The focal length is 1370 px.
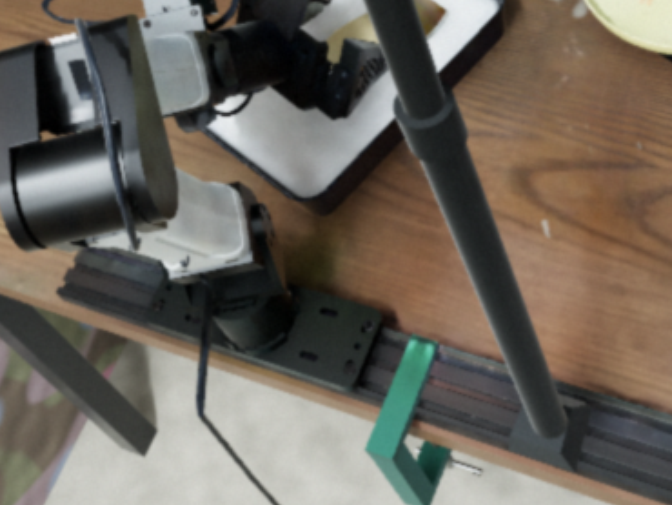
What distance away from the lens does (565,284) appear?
1113 mm

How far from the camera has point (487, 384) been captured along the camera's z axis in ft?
3.511

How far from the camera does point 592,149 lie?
1.163 meters

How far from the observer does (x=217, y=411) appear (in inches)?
78.13

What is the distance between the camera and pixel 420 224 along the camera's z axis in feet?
3.849

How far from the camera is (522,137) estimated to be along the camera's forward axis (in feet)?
3.894

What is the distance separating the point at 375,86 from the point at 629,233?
0.257m

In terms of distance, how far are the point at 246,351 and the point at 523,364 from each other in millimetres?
295

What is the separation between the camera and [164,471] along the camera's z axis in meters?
1.962

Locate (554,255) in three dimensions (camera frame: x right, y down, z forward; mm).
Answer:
(175, 1, 1127)

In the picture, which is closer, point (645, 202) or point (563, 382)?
point (563, 382)

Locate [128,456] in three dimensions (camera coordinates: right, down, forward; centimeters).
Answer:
(-30.0, 29.5, 198.8)

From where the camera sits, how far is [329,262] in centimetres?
117.9

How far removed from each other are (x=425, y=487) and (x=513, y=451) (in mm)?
123

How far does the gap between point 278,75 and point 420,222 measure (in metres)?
0.174

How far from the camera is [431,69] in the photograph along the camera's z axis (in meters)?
0.636

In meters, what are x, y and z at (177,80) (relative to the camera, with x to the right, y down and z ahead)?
(-0.110, -0.118, 0.939)

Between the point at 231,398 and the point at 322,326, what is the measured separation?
2.955 ft

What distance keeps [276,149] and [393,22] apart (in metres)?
0.619
